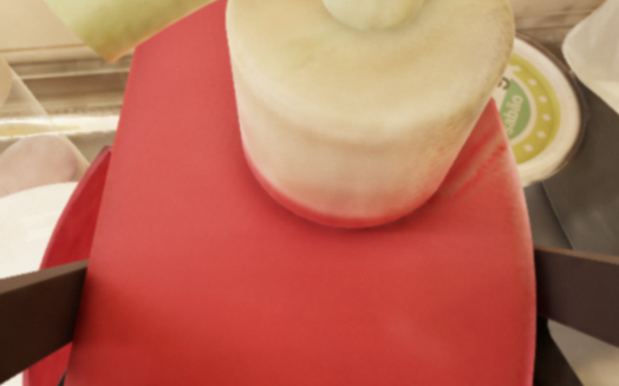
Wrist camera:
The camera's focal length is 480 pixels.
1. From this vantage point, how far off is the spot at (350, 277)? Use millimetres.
Approximately 69 mm.
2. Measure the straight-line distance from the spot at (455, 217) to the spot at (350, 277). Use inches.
Best guess: 0.7 in.
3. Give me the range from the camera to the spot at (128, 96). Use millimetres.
The depth is 81 mm.
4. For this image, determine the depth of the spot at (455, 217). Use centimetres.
Maybe 7.3 cm.
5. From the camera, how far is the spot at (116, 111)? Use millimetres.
About 384 mm from the camera.
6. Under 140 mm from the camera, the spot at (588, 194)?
No
